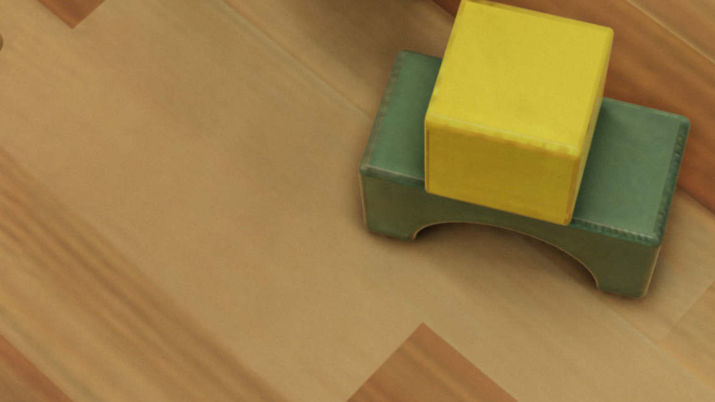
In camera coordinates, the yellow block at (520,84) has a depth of 30 centimeters.
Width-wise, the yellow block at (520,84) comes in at 3 centimeters.
